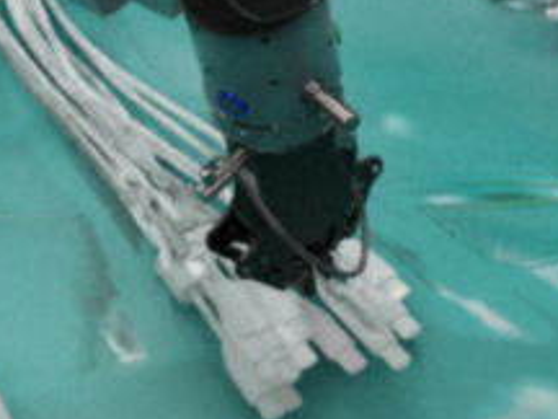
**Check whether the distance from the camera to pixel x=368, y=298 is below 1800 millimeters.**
yes

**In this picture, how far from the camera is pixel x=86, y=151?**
Its depth is about 876 millimeters.

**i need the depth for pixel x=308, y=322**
The depth is 779 millimeters.

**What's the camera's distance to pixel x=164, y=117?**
Pixel x=164, y=117 sits about 893 millimeters away.

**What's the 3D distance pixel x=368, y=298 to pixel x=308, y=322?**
About 34 millimeters.

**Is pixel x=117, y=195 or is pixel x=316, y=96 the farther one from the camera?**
Pixel x=117, y=195 is the more distant one.

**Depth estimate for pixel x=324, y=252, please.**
757 millimeters.

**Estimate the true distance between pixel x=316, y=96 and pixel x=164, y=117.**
The distance is about 294 millimeters.

